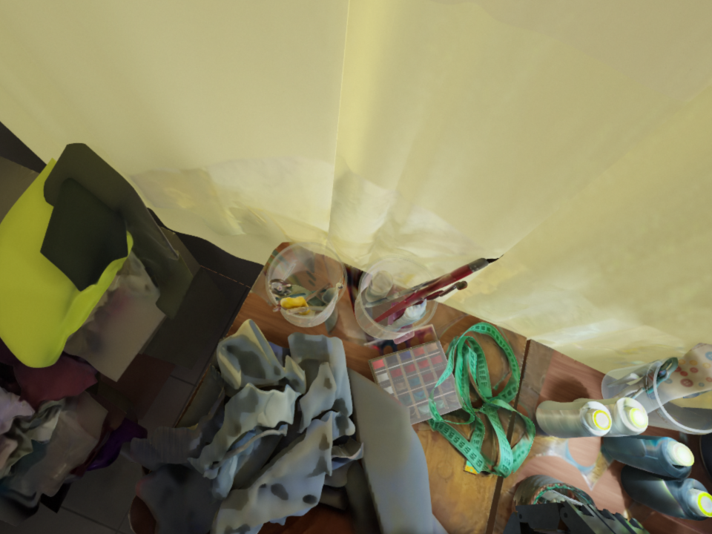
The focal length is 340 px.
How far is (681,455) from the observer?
0.478 metres

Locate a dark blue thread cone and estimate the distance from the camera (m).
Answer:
(653,455), 0.490 m

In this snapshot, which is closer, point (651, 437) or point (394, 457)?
point (394, 457)

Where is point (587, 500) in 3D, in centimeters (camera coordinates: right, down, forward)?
(33.8, 34.6, 50.1)

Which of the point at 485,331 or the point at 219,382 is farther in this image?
the point at 485,331

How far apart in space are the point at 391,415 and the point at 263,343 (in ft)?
0.679

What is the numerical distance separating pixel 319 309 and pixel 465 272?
22.1cm

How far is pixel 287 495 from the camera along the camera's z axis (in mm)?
429

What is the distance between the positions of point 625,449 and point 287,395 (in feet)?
1.729

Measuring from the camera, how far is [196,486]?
1.555 feet

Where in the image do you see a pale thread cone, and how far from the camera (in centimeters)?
[557, 414], 53.2 centimeters

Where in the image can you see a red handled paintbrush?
[441, 281]

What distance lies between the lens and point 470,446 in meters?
0.544

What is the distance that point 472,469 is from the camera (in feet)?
1.765

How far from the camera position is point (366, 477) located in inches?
18.51

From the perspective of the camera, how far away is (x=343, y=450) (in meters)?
0.470

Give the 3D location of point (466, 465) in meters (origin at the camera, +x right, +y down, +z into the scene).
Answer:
(0.175, 0.317, 0.539)

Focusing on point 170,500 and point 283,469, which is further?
point 170,500

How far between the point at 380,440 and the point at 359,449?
0.034 meters

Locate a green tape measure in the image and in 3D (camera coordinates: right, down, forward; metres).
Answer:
[475, 364], at (0.203, 0.171, 0.585)

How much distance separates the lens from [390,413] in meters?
0.486
